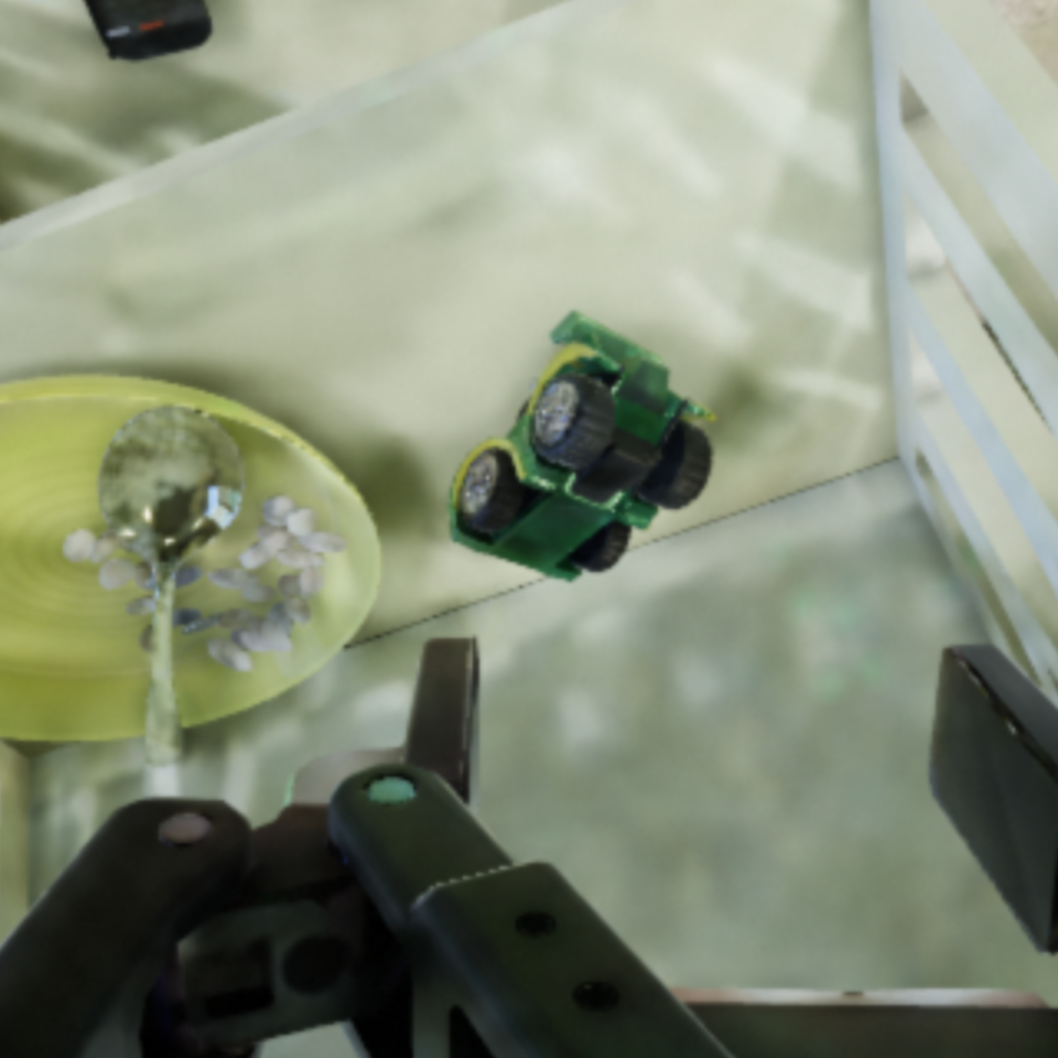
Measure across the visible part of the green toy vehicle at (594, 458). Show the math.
True size ≈ 8.1 cm
Opposite edges: (522, 565), (661, 359)
Apparent size = √((661 − 522)² + (565 − 359)²) = 249 px
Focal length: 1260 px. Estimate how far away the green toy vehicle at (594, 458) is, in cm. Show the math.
Distance = focal length × true size / apparent size = 1260 × 8.1 / 249 = 41.0 cm
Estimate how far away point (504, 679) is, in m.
0.476
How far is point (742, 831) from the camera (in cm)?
42.2
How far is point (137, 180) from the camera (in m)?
0.325
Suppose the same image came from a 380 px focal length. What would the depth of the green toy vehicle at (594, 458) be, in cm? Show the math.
Distance = focal length × true size / apparent size = 380 × 8.1 / 249 = 12.4 cm
